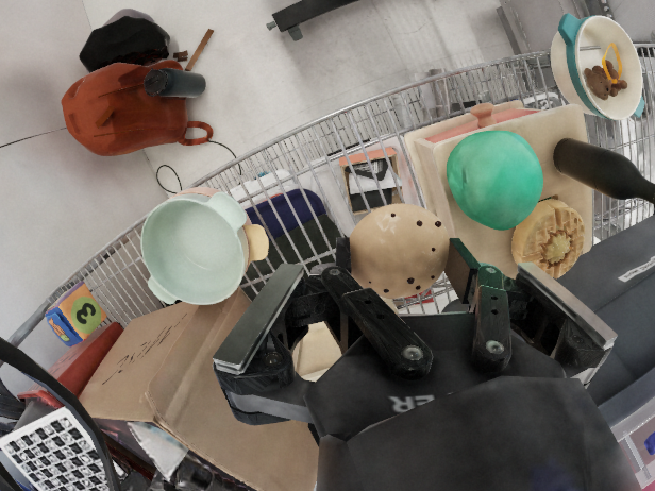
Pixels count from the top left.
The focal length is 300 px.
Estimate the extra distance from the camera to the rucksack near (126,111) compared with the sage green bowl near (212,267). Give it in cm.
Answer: About 29.8 centimeters.
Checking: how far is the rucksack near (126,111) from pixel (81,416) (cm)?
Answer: Straight line: 85.9 centimeters.
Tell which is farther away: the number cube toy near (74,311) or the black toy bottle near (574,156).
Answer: It's the number cube toy.
